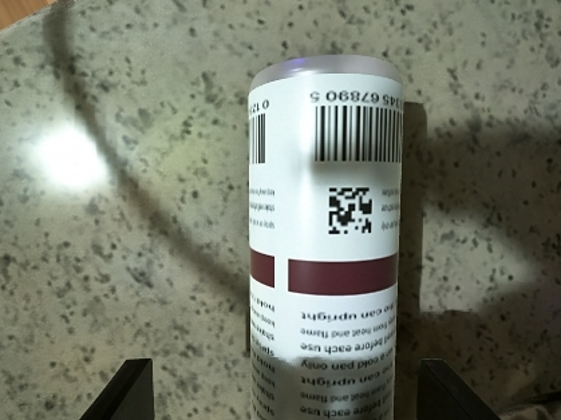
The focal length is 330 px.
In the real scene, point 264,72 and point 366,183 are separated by 5 cm, point to point.
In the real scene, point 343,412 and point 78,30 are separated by 18 cm, point to point.
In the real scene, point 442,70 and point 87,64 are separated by 15 cm, point to point.
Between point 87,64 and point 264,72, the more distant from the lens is point 87,64.
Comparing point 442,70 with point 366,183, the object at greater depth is point 442,70.
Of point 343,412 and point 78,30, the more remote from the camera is point 78,30.
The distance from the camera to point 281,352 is 10 cm.
